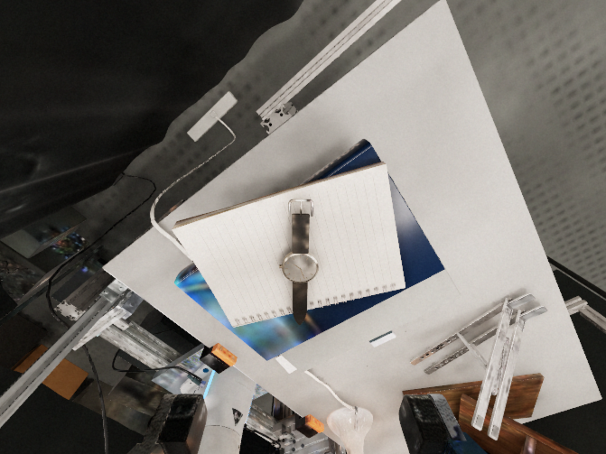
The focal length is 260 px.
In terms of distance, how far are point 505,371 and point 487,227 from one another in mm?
255

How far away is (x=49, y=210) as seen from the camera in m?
0.86

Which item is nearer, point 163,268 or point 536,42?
point 163,268

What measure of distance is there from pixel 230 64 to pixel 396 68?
0.84 m

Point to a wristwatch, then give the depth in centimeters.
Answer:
(296,268), 24.0 centimeters

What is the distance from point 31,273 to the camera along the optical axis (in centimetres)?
112.3

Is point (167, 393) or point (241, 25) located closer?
point (241, 25)

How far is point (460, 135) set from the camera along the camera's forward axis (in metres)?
0.35

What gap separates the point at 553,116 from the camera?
1153mm

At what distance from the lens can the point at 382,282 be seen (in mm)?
260

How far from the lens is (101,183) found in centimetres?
106.4

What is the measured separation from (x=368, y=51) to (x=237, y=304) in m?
1.13

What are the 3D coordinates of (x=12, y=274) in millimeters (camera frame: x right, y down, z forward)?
(-1316, 218, 1123)

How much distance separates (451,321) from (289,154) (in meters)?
0.44

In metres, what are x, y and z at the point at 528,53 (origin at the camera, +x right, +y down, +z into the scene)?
(0.891, -0.684, 1.048)

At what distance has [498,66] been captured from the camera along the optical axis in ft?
3.49

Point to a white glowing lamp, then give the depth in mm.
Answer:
[343, 419], 606 mm

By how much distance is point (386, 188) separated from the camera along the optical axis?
0.21 metres

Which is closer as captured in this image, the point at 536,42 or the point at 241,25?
the point at 241,25
